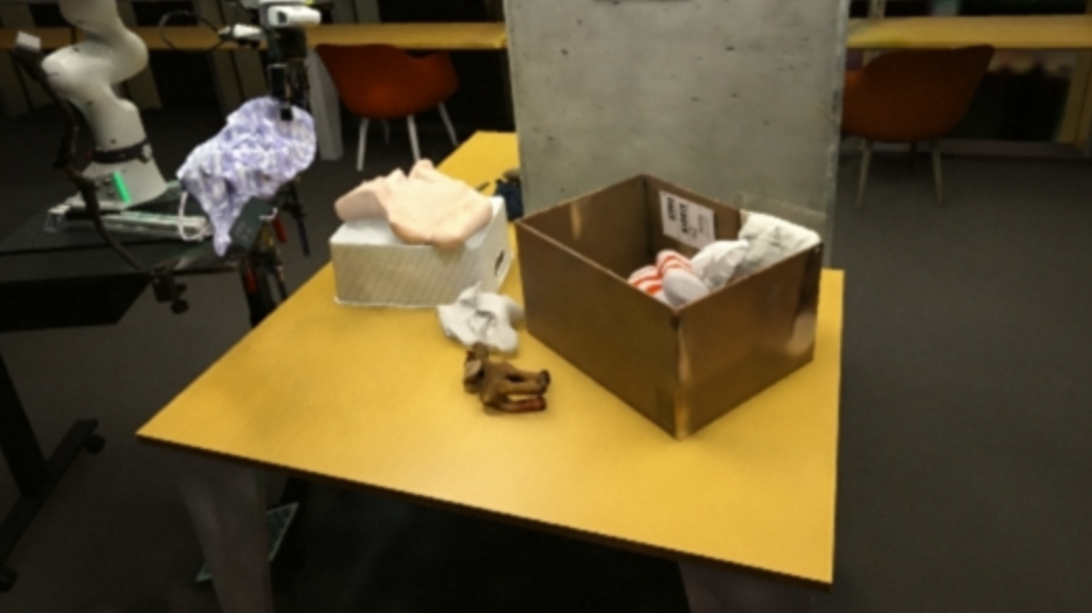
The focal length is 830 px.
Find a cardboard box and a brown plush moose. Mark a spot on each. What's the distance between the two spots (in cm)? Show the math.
Cardboard box: at (643, 354), depth ≈ 144.7 cm
Brown plush moose: at (496, 372), depth ≈ 159.1 cm
Gap across the image ≈ 26.9 cm
Depth gap = 159.1 - 144.7 = 14.4 cm
Total distance = √(gap across the image² + depth gap²) = √(26.9² + 14.4²) = 30.5 cm
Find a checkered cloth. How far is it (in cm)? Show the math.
Pixel: (231, 169)
Edge pixels: (200, 145), (273, 195)
Span in pixels = √((273 - 200)² + (195 - 145)²) = 88 px
Real span ≈ 15.1 cm
Depth = focal length · real span / span in pixels = 830 · 15.1 / 88 = 142.4 cm
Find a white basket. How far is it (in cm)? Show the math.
Pixel: (371, 273)
Edge pixels: (334, 274), (511, 245)
Span in pixels = √((511 - 334)² + (274 - 245)²) = 179 px
Real span ≈ 43.4 cm
Depth = focal length · real span / span in pixels = 830 · 43.4 / 179 = 201.2 cm
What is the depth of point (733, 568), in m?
1.215
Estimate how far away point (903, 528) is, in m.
2.178
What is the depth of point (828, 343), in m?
1.675
